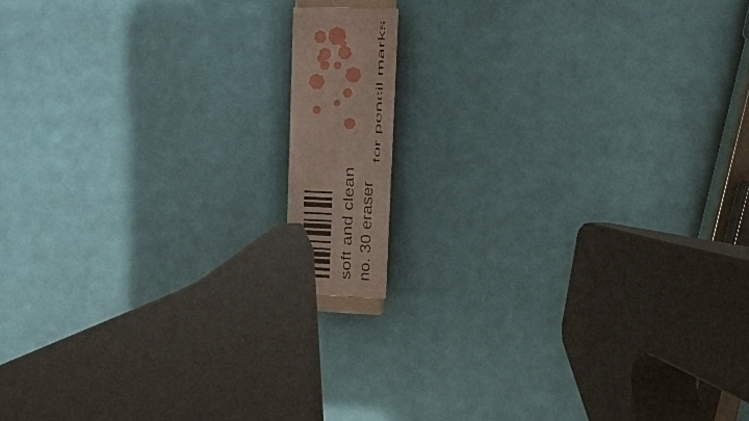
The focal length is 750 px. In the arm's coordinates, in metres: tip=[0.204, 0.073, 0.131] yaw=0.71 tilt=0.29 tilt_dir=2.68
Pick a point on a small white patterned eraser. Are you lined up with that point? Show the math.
Small white patterned eraser: pixel (334, 56)
Going straight down, the gripper lands at: (404, 197)
Offset right in the image ≈ -0.012 m
Offset up in the image ≈ 0.024 m
Image right, in the arm's axes = (cos(yaw), sin(yaw)) = (cos(0.71), sin(0.71)) = (0.758, 0.652)
Image up, in the arm's axes = (-sin(yaw), cos(yaw)) = (-0.652, 0.758)
Move = offset right × image right + offset up × image up = -0.012 × (0.758, 0.652) + 0.024 × (-0.652, 0.758) = (-0.025, 0.010) m
Goal = tip + move = (0.204, 0.073) + (-0.025, 0.010) = (0.179, 0.083) m
Distance to move = √((-0.025)² + 0.010²) = 0.027 m
Lined up (within 0.02 m)? 0.027 ≥ 0.02, so no
